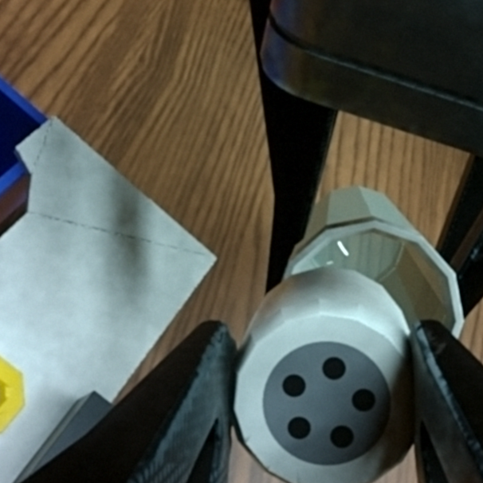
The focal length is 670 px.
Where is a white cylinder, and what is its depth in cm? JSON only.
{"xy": [351, 356], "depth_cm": 9.7}
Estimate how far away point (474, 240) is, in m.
0.152
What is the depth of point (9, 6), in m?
0.314
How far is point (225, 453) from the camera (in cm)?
9.8
